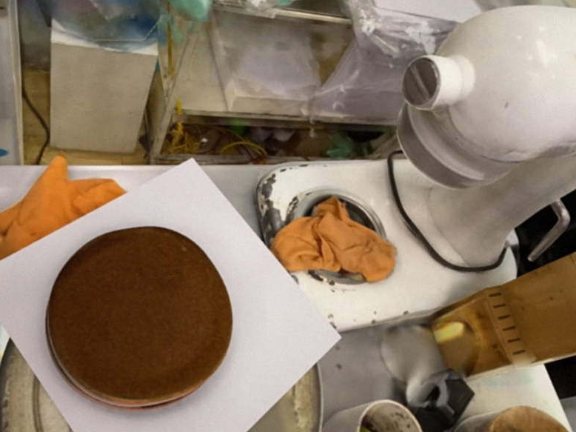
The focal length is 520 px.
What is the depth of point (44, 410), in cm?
42.6
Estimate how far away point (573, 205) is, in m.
0.937
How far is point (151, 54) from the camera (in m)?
1.253
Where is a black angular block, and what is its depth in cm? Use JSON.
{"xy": [430, 399], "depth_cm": 61.8}
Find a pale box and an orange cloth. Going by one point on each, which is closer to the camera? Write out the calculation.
Pale box: at (98, 77), depth ≈ 129.6 cm
Orange cloth: at (326, 229), depth ≈ 67.4 cm
Depths: 67.4 < 129.6
Closer: orange cloth
